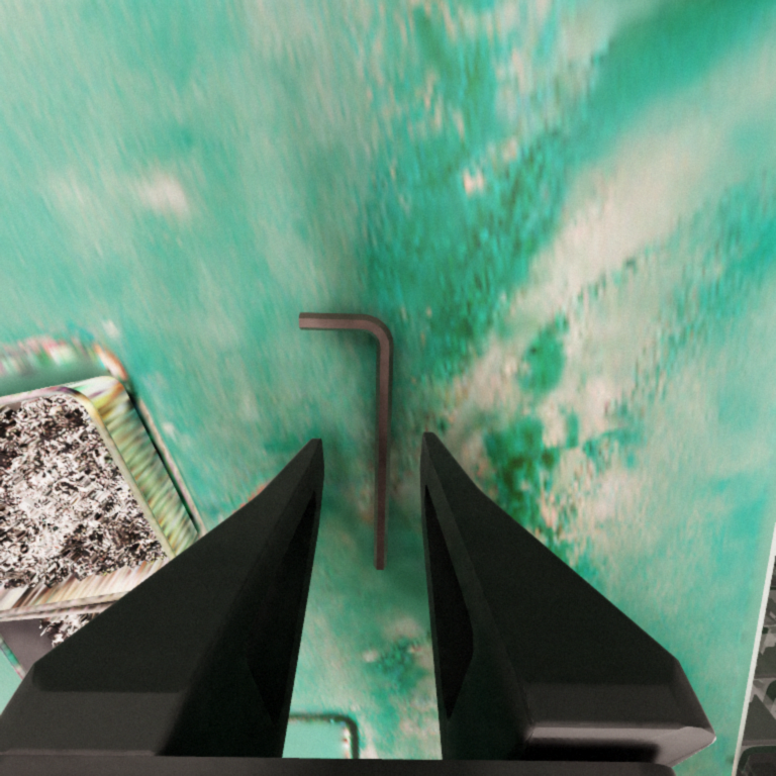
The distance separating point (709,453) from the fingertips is 4.7 in.
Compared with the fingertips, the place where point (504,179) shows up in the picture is higher.
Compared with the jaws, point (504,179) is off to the right.
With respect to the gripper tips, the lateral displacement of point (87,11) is 2.7 in left.
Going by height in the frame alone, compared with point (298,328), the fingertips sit lower.
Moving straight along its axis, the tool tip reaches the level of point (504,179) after 1.5 in.
